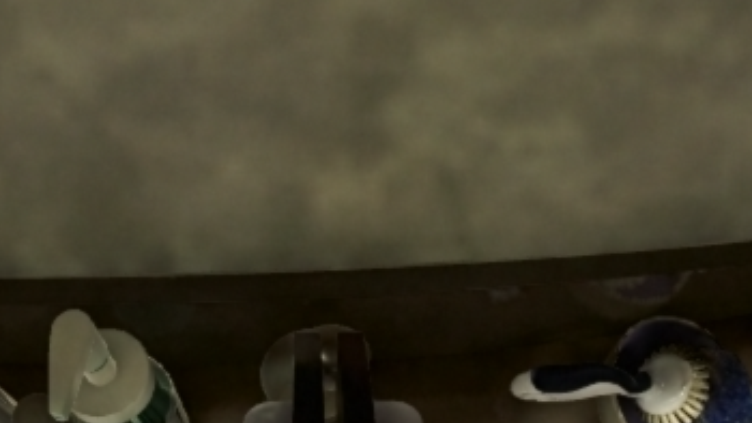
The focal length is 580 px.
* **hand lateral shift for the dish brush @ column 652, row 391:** Right: 0.249 m.
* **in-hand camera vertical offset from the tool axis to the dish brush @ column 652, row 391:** Down: 0.175 m.
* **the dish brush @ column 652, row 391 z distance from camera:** 0.367 m.
